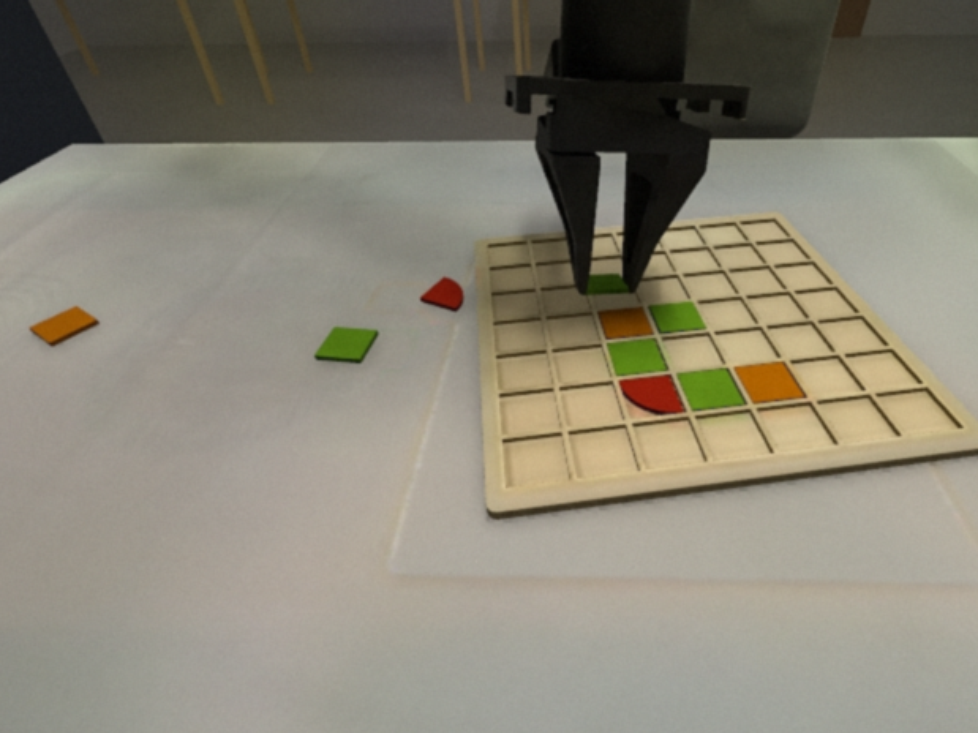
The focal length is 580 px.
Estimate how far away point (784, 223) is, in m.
0.403
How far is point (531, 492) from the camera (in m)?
0.237
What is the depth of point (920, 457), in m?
0.248
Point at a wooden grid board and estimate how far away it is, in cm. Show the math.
Pixel: (839, 359)
Endpoints: (480, 380), (887, 326)
Apparent size = sqrt((887 - 480)^2 + (380 - 326)^2) = 411 px
Real size ≈ 21.9 cm
Distance = focal length * real size / apparent size = 580 * 21.9 / 411 = 30.9 cm
